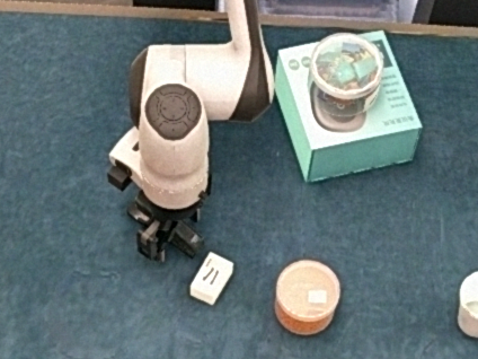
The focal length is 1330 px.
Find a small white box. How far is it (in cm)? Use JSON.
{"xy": [213, 264], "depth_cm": 186.9}
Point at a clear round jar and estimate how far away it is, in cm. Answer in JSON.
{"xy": [327, 103], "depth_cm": 188.5}
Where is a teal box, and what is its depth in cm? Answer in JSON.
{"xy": [398, 128], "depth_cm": 190.6}
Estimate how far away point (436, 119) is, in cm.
202.6
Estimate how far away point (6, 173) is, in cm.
195.3
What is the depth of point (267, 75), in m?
1.68
